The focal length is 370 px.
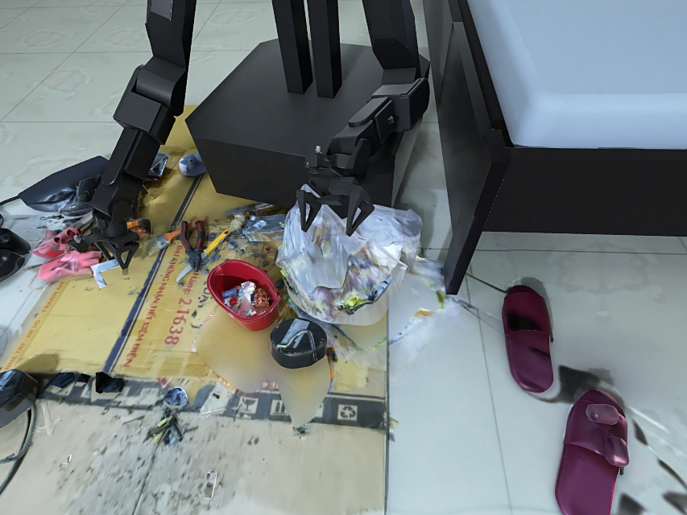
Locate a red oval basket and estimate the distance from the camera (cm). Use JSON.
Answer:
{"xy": [238, 267], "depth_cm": 93.5}

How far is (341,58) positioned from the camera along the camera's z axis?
1.200 m

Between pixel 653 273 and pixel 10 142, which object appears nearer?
pixel 653 273

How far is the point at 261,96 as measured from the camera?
1082mm

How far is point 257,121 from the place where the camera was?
39.64 inches

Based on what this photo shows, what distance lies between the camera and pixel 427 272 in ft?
3.214

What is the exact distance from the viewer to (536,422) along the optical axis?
73.8cm

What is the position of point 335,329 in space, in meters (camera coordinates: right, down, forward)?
(-0.018, 0.175, 0.883)

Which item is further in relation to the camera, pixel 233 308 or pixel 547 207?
pixel 233 308

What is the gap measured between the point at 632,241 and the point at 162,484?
128.7cm

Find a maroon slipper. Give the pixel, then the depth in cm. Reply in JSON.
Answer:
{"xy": [592, 443], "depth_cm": 66.8}

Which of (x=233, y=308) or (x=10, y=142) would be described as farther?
(x=10, y=142)

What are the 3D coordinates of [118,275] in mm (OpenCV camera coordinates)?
(-621, 50, 1016)

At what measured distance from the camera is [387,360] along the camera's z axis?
84.5cm

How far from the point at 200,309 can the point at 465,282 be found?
690 millimetres

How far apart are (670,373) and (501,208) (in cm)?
53.9

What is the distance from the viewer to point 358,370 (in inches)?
32.33

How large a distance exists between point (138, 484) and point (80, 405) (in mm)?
230

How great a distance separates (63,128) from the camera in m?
1.471
